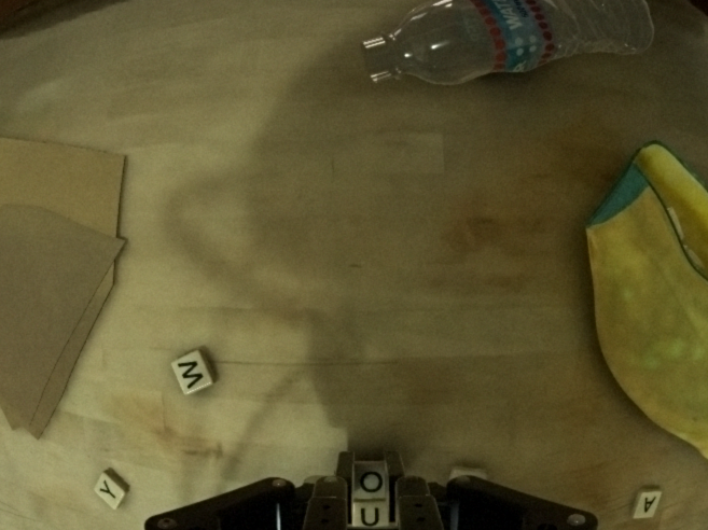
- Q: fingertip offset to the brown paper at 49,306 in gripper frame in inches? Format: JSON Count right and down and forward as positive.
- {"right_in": -7.8, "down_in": -2.9, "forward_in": 0.2}
